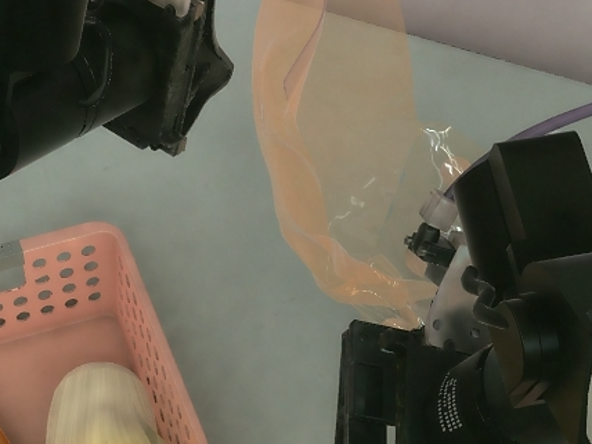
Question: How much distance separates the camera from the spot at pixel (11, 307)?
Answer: 985 mm

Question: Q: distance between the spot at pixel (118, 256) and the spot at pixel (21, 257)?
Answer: 62 mm

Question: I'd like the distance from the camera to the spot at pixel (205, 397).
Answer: 991 mm

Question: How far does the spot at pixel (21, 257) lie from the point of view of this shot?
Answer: 954 mm

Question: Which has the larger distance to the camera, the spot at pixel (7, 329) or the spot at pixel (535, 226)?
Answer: the spot at pixel (7, 329)

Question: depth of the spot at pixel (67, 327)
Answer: 1017 mm

